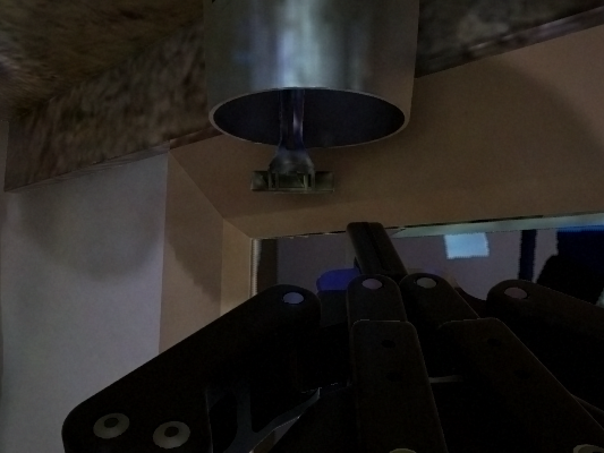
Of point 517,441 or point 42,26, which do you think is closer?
point 517,441

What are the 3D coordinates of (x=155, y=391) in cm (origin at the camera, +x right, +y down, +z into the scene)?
(-2.4, 2.7, 9.1)

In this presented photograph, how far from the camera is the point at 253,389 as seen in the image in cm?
12.3

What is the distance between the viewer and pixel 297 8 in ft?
0.60

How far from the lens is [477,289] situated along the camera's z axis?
228 millimetres

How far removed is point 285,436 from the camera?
89 mm

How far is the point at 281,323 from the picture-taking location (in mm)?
112

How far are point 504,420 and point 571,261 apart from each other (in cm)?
13.9

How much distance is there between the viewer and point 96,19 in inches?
14.22

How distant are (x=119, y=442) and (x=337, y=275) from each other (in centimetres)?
7.3

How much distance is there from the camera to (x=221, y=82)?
0.647 ft

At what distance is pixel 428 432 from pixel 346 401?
18 mm

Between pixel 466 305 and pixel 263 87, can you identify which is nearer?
pixel 466 305

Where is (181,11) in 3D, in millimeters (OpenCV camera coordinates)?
(-76, -136, 350)

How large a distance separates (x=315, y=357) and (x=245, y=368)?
2.1cm

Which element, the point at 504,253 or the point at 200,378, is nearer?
the point at 200,378

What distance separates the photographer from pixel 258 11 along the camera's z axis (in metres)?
0.19

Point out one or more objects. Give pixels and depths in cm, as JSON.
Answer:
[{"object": "razor", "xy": [286, 171], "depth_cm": 25.8}]
